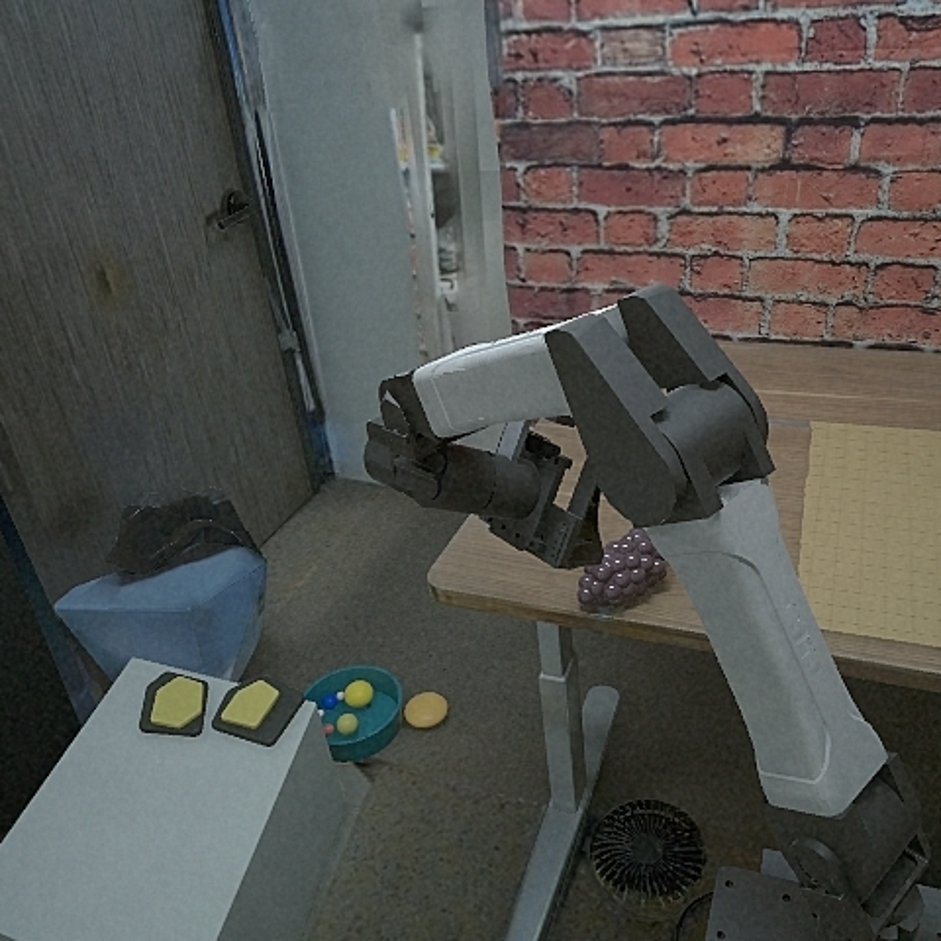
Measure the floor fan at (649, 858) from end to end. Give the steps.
Real size ≈ 21.2 cm
Opposite edges: (605, 814), (691, 900)
Size in pixels = √((691 - 605)² + (900 - 814)²) = 122 px
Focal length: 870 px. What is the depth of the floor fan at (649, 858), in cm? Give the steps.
Distance from the camera = focal length × real size / size in pixels = 870 × 21.2 / 122 = 151.2 cm
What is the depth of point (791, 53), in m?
1.262
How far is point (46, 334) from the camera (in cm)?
180.5
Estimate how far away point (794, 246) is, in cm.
139.2
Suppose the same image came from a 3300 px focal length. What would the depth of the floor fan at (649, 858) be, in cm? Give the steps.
Distance from the camera = focal length × real size / size in pixels = 3300 × 21.2 / 122 = 573.4 cm
